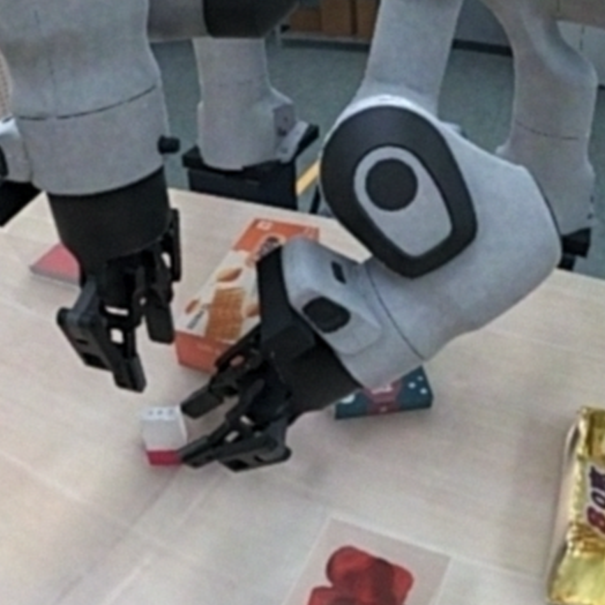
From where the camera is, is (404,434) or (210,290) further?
(210,290)

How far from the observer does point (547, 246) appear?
14.18 inches

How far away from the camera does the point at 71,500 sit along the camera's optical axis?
0.47 meters

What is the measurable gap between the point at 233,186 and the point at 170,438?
0.55 meters

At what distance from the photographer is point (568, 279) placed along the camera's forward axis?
710mm

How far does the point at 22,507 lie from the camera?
1.516 ft

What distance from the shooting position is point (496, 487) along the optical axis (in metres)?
0.49

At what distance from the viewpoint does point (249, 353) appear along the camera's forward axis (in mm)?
512

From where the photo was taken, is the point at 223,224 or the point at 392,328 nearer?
the point at 392,328

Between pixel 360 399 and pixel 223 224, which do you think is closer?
pixel 360 399

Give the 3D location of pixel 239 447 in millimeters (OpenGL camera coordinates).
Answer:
(-45, -109, -427)

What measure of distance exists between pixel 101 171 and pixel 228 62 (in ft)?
2.01

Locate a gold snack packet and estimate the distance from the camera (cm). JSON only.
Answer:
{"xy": [598, 508], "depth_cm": 40.8}

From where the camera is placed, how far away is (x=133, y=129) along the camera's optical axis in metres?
0.28

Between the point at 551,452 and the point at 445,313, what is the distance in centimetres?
23.5

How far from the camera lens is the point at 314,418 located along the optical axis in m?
0.55

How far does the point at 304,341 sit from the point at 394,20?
0.832 feet

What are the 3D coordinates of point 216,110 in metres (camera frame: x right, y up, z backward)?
(-0.131, 0.304, -0.880)
